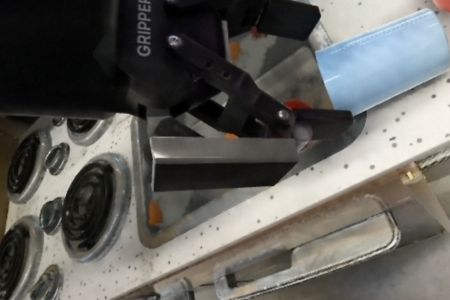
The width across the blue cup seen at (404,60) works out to 4.1 cm.
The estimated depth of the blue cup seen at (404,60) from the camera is 16.3 cm.
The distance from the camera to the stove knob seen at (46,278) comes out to 36.3 cm.
